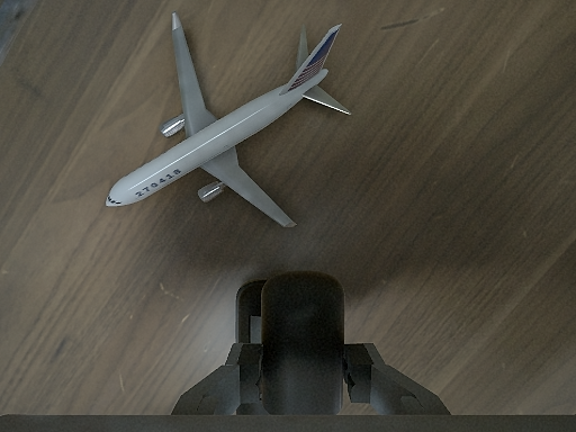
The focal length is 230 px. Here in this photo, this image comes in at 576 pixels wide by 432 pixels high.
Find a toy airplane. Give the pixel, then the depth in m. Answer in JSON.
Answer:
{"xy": [207, 141], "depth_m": 0.122}

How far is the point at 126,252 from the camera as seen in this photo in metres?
0.152

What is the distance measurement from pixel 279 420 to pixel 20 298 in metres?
0.196

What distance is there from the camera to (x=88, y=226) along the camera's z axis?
15.1 cm

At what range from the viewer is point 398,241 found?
0.492 feet

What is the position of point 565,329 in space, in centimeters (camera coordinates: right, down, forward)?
(18.2, 7.4, 15.4)

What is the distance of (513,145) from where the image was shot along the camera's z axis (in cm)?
14.4

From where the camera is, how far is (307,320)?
0.343 ft

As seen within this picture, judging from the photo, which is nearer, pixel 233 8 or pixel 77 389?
pixel 233 8

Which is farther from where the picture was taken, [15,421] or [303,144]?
[303,144]

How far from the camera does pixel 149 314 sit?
0.156 metres

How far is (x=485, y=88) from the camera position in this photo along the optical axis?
141 millimetres

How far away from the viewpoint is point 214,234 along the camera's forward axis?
5.93 inches

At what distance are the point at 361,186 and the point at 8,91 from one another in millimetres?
225

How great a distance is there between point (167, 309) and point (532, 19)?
0.939 ft

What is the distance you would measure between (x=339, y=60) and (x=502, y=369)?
22.7 cm

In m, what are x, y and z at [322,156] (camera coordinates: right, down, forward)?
(0.021, -0.037, 0.146)

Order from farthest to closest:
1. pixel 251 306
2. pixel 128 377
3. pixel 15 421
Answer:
pixel 128 377 → pixel 251 306 → pixel 15 421
